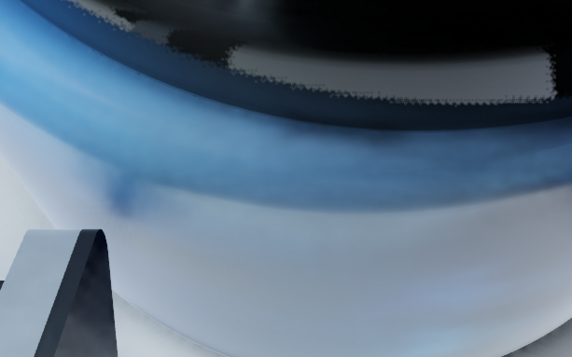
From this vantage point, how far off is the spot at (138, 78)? 102 millimetres
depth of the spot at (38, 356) 106 millimetres
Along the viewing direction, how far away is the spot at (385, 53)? 87 millimetres
